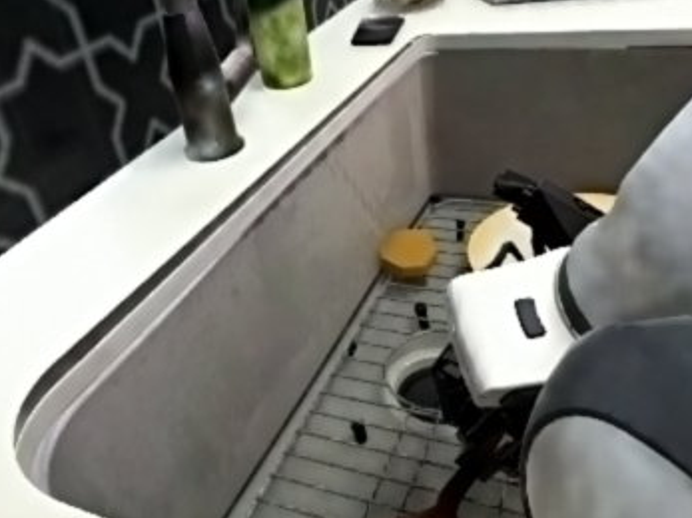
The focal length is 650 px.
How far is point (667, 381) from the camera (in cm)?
16.2
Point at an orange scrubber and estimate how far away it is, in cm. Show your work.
Location: (419, 252)
Endpoints: (381, 253), (436, 253)
Apparent span = 436 - 381 = 55 px
Physical span: about 6.7 cm
Depth = focal length * physical span / apparent span = 650 * 6.7 / 55 = 79.2 cm
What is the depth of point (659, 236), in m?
0.242
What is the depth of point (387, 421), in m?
0.645
